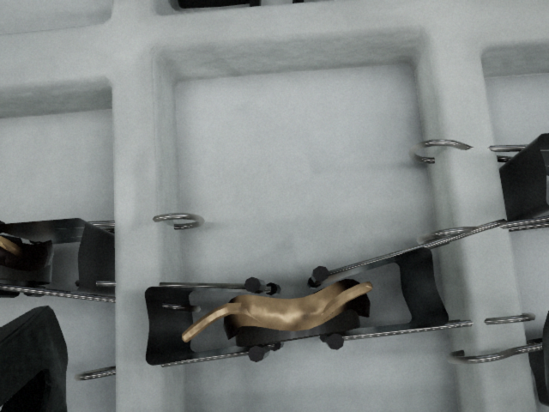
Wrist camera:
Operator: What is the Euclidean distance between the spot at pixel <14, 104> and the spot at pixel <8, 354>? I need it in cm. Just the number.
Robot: 12.8
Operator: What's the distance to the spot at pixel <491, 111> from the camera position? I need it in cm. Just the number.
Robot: 18.5
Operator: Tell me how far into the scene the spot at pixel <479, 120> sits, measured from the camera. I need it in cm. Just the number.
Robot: 15.9
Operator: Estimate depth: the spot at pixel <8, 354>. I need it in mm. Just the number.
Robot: 84
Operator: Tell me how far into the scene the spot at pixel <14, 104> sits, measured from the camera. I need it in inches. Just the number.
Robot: 7.3
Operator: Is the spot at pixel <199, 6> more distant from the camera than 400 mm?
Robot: no
